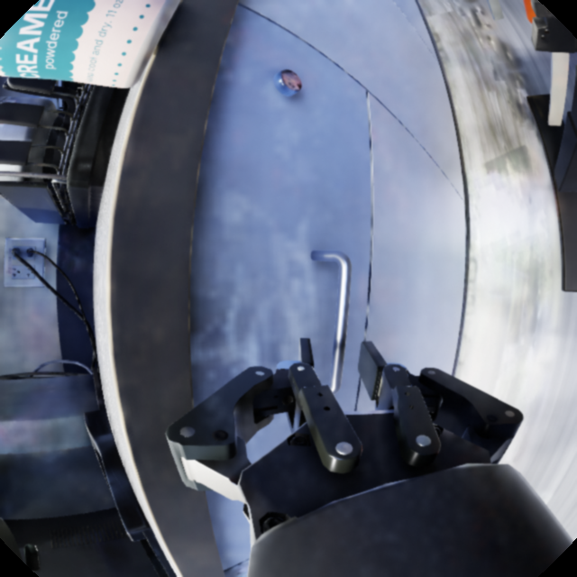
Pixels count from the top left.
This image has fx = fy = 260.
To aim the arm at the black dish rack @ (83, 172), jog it 24.0 centimetres left and 15.2 centimetres up.
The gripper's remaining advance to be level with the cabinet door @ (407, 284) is 14.1 centimetres.
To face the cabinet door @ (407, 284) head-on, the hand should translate 11.2 centimetres right and 2.0 centimetres up.
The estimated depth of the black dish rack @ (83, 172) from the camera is 19.2 centimetres.
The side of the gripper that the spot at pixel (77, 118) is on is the left.
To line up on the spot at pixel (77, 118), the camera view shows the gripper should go up.
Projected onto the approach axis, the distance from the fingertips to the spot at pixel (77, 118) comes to 9.7 centimetres.
